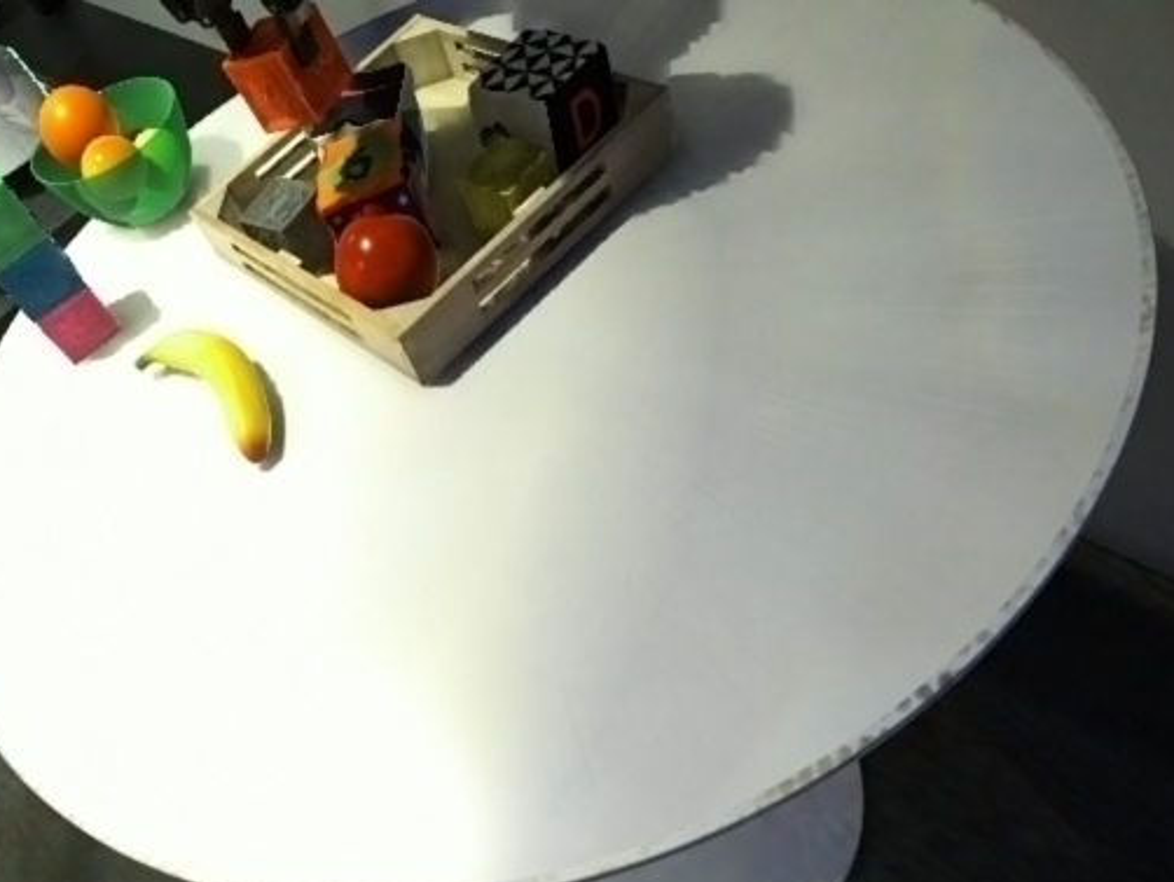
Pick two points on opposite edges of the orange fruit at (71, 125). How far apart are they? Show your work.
True span ≈ 6.9 cm
Opposite edges: (46, 147), (102, 98)
Span in pixels = √((102 − 46)² + (147 − 98)²) = 74 px
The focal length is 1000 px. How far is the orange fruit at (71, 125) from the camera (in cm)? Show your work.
Depth = focal length × true span / span in pixels = 1000 × 6.9 / 74 = 93.2 cm
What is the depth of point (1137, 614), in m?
1.505
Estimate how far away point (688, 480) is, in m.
0.603
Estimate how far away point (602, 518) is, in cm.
60.9
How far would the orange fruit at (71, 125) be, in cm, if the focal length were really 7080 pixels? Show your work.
Depth = focal length × true span / span in pixels = 7080 × 6.9 / 74 = 660.2 cm
